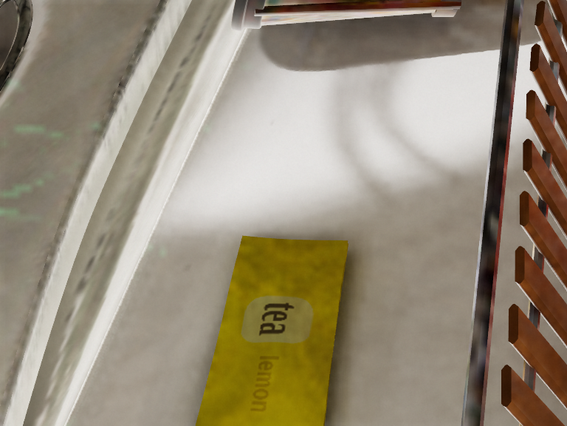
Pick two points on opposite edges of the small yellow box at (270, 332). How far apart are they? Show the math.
True size ≈ 2.7 cm
Edge pixels: (220, 326), (334, 341)
Apparent size = sqrt((334 - 220)^2 + (341 - 326)^2) = 115 px
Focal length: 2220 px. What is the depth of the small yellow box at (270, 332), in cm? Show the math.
Depth = focal length * true size / apparent size = 2220 * 2.7 / 115 = 52.1 cm
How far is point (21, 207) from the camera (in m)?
0.596
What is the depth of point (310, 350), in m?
0.511
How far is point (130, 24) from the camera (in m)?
0.642
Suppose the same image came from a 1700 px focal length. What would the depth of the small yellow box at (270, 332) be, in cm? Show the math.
Depth = focal length * true size / apparent size = 1700 * 2.7 / 115 = 39.9 cm
